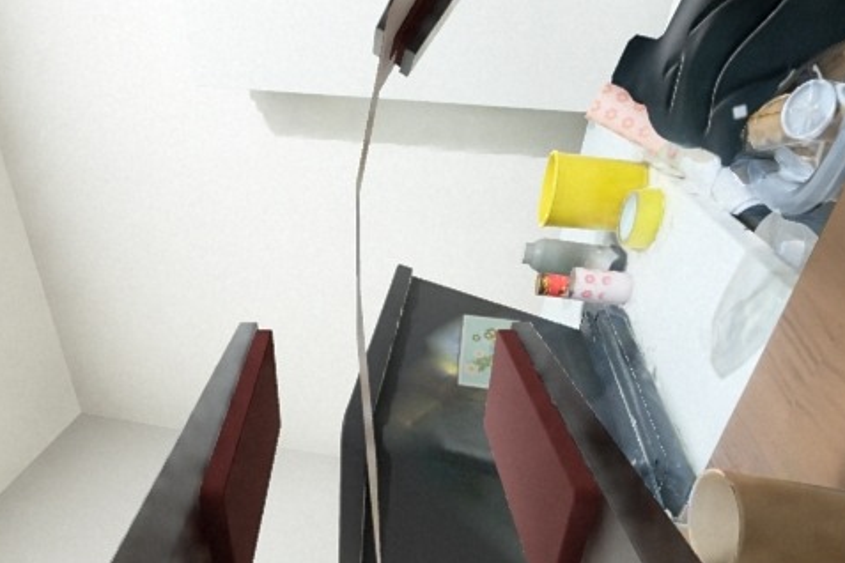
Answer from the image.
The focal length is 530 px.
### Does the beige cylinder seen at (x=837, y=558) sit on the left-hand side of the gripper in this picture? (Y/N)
N

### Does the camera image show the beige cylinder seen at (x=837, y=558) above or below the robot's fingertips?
below

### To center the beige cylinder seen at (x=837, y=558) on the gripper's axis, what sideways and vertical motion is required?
right: 25.0 centimetres, down: 18.5 centimetres

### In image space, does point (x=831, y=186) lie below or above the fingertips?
above

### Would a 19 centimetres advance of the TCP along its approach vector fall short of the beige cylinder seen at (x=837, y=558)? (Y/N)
N

